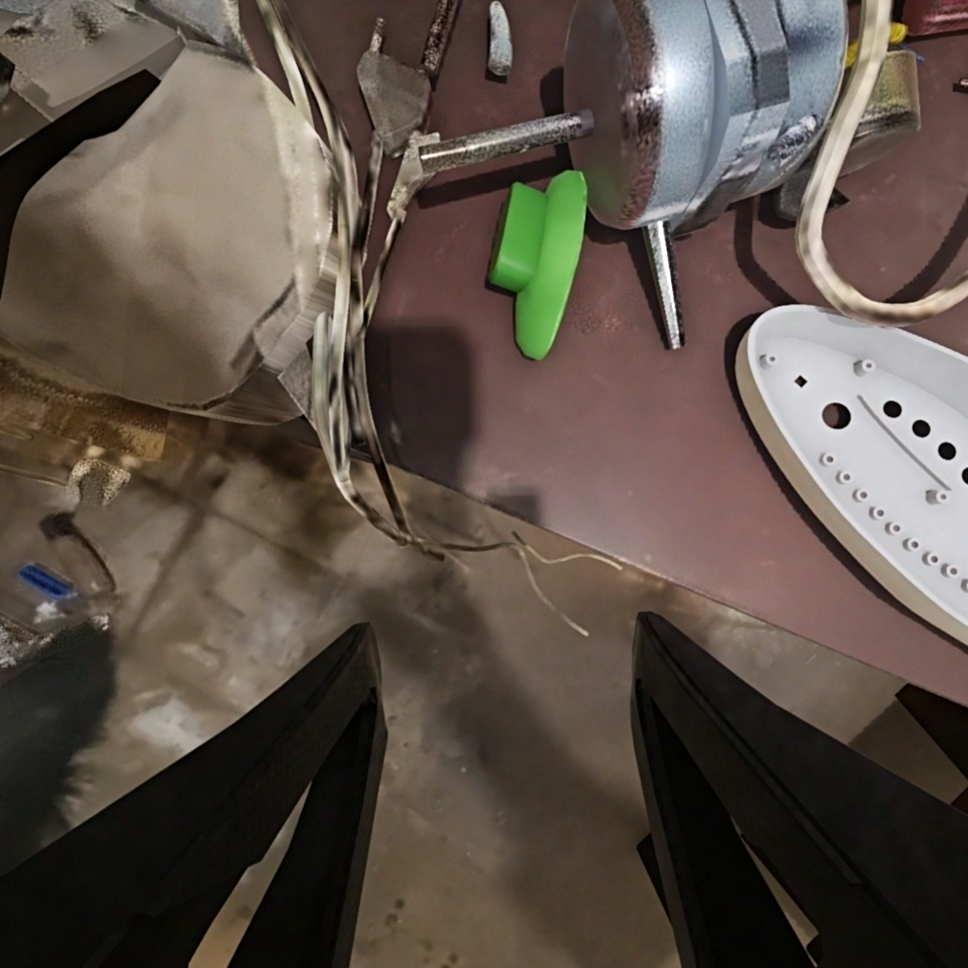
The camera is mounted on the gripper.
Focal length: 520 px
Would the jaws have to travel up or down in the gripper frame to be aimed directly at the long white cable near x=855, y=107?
up
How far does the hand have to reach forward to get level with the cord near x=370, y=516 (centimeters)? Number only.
13.6
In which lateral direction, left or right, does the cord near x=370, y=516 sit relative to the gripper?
left
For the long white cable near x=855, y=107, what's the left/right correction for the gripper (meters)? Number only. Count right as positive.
+0.121
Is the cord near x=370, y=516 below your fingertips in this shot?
No
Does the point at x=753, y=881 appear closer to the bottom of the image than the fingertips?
Yes
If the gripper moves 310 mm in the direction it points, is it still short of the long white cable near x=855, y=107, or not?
No
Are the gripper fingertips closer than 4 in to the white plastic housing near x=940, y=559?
No
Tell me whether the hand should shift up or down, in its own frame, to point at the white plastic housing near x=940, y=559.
down
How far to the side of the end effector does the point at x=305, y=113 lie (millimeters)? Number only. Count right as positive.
-81
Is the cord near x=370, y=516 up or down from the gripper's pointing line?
down
